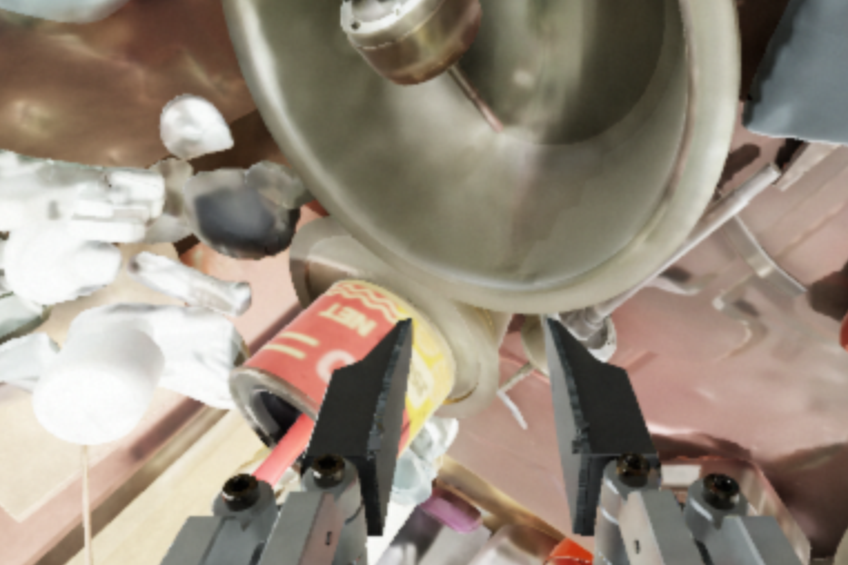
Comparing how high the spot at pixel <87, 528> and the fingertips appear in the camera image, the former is lower.
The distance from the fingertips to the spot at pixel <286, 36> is 14.5 cm.
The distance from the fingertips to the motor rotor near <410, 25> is 10.2 cm.
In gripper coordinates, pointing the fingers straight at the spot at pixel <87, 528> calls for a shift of 22.7 cm left and 19.7 cm down.
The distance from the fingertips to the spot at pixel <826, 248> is 15.2 cm.
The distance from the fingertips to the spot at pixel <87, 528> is 31.7 cm.
